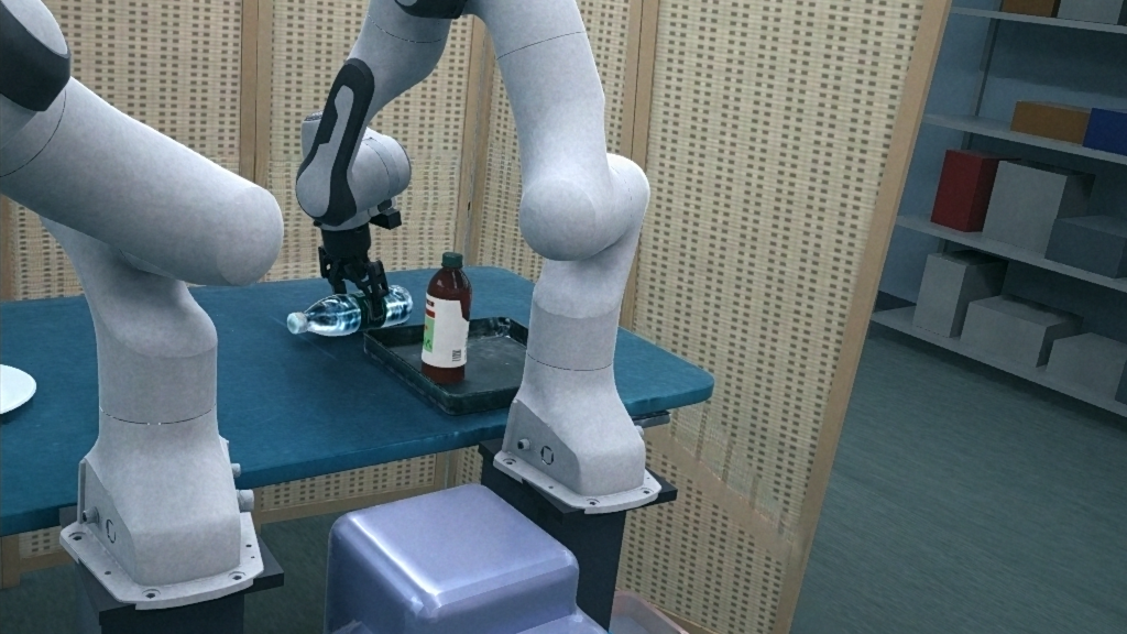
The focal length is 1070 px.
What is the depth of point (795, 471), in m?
2.060
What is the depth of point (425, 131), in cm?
240.7
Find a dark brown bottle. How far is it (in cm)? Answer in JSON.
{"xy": [439, 332], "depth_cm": 156.6}
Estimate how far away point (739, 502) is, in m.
2.145
